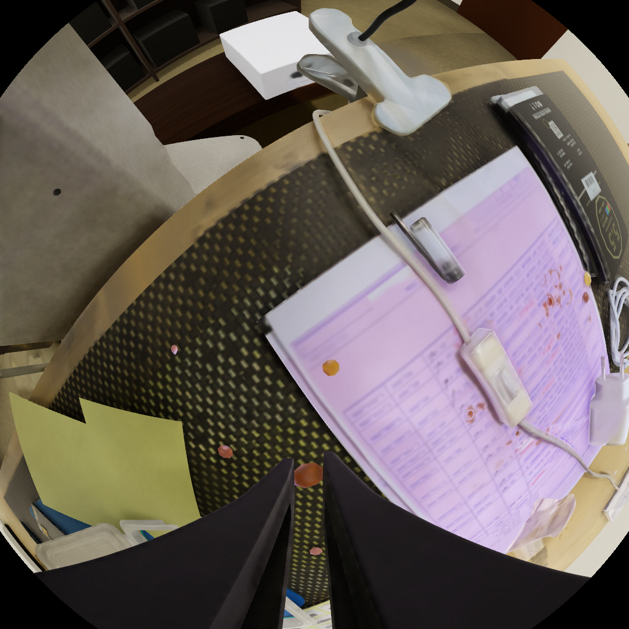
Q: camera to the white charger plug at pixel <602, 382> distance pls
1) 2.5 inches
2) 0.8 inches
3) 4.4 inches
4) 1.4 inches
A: 3
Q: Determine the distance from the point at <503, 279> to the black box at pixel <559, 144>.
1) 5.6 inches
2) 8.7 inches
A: 1
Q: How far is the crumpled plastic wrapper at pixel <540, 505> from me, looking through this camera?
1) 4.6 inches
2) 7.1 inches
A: 1
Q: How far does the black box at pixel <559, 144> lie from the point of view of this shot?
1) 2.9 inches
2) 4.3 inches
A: 2
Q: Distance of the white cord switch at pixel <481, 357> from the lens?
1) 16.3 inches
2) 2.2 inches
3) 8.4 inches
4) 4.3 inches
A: 4
